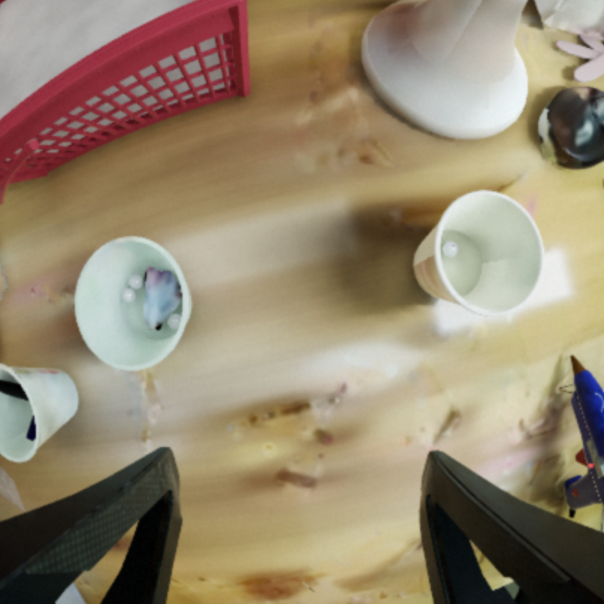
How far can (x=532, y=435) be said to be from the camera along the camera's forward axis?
0.859ft

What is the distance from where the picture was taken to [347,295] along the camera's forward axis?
10.49 inches

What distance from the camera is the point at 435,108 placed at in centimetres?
23.9

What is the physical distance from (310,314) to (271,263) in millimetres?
47

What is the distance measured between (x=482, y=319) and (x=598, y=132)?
215mm

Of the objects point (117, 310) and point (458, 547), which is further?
point (117, 310)

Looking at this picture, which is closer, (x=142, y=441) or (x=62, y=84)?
(x=62, y=84)

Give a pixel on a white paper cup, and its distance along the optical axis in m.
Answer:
(471, 280), 0.252 m

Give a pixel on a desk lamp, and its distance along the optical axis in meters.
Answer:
(474, 56), 0.198 meters

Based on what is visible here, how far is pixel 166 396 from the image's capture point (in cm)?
27.0

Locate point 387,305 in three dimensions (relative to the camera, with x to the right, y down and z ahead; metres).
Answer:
(0.063, 0.003, 0.266)

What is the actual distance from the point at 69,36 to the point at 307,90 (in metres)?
0.192

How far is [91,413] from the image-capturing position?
0.892ft

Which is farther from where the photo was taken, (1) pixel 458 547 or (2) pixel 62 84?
(2) pixel 62 84

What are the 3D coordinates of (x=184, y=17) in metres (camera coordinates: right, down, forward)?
(-0.064, -0.146, 0.144)

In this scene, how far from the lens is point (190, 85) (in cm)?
22.5

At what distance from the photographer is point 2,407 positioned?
0.740 feet

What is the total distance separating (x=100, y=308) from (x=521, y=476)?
0.372 metres

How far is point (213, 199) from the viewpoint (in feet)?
0.884
